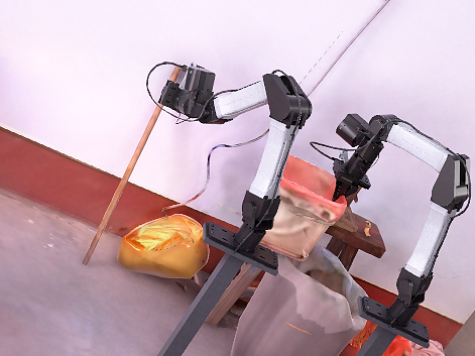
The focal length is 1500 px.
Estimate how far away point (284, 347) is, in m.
4.010
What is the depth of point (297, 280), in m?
3.967
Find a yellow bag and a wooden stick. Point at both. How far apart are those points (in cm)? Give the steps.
Yellow bag: at (152, 247), depth ~ 419.5 cm
Wooden stick: at (158, 110), depth ~ 408.6 cm
Difference in the image plane ~ 37.6 cm
Depth difference = 419.5 - 408.6 = 10.9 cm
Distance = sqrt(difference in the image plane**2 + depth difference**2) = sqrt(37.6**2 + 10.9**2) = 39.1 cm
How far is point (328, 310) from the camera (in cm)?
396.1
